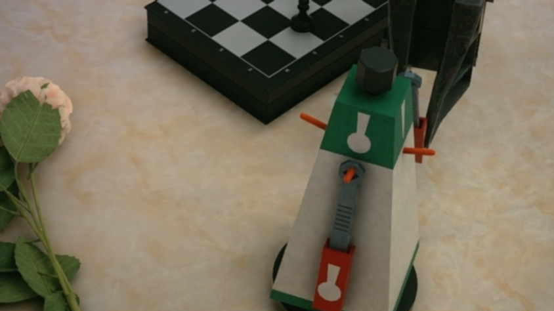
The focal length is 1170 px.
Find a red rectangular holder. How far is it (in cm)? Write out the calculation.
Location: (329, 293)
Edges: (318, 273), (349, 280)
Span in the image = √((349 - 318)² + (280 - 273)²) = 32 px
True span ≈ 2.2 cm
Depth = focal length · true span / span in the image = 1170 · 2.2 / 32 = 80.4 cm
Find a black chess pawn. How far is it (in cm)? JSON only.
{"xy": [306, 25], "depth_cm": 105.5}
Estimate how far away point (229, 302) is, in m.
0.890
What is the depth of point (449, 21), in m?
0.920
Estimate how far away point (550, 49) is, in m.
1.138
